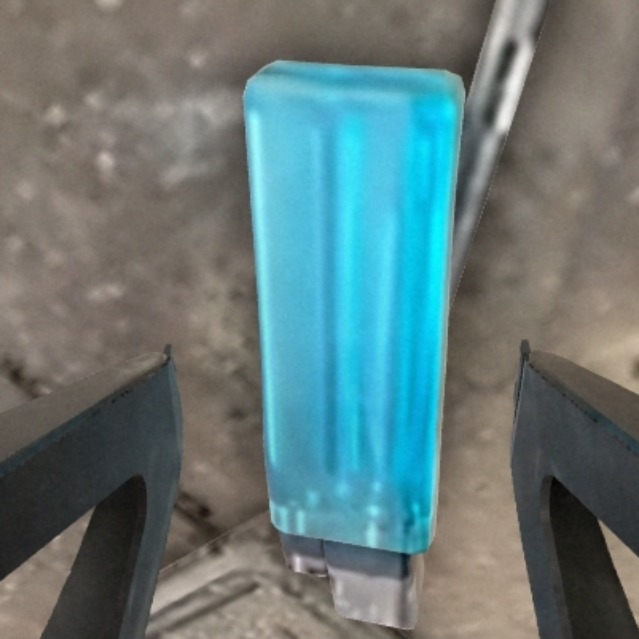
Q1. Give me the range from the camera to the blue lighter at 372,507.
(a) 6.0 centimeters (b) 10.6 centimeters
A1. b

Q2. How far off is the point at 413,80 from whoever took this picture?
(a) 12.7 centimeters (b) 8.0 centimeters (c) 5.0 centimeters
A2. b

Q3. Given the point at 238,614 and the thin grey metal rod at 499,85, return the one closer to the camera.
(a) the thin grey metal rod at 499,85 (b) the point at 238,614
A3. a

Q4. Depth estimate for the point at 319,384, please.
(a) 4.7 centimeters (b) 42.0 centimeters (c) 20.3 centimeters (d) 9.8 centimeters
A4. d

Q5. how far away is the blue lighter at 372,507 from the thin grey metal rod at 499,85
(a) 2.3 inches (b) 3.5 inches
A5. a

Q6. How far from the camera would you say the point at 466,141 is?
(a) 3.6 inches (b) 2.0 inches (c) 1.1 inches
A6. a

